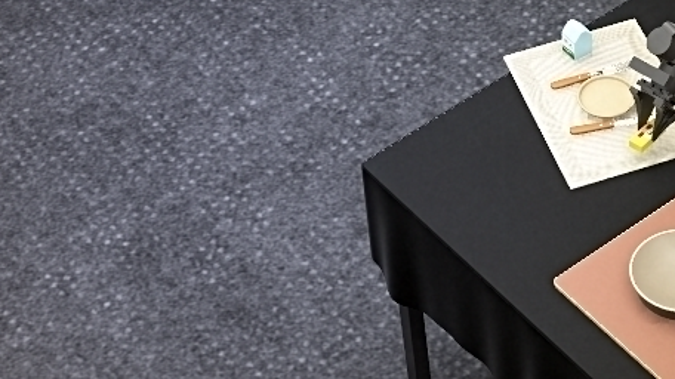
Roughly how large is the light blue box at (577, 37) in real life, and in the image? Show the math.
True size ≈ 8.1 cm
Edge pixels: (577, 22), (577, 58)
Size in pixels = 58 − 22 = 36 px
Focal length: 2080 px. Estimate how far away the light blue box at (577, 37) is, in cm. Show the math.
Distance from the camera = focal length × true size / size in pixels = 2080 × 8.1 / 36 = 468.0 cm
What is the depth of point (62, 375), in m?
4.93
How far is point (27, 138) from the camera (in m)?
5.50
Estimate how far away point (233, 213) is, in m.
5.25
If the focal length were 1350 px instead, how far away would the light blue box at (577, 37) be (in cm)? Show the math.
Distance from the camera = focal length × true size / size in pixels = 1350 × 8.1 / 36 = 303.8 cm
